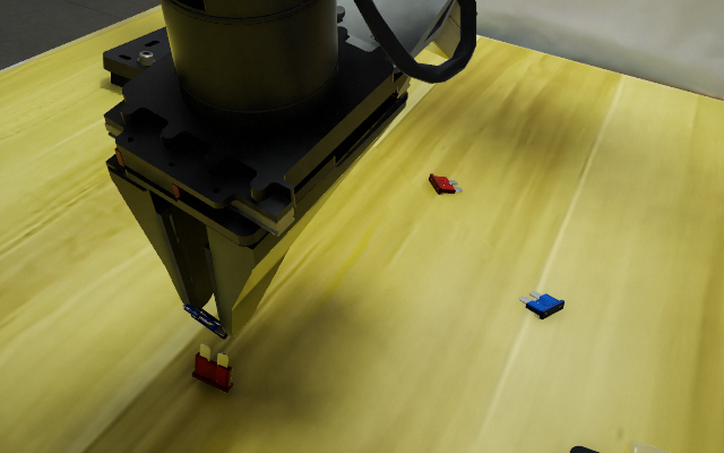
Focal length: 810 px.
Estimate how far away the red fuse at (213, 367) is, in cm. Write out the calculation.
True span ~ 1.9 cm
Endpoints: (194, 358), (231, 376)
Apparent span = sqrt((231 - 194)**2 + (376 - 358)**2) = 41 px
Depth = focal length * true span / apparent span = 810 * 1.9 / 41 = 37.5 cm
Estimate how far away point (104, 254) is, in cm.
43.7
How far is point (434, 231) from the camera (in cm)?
50.2
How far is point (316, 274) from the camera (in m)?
0.45
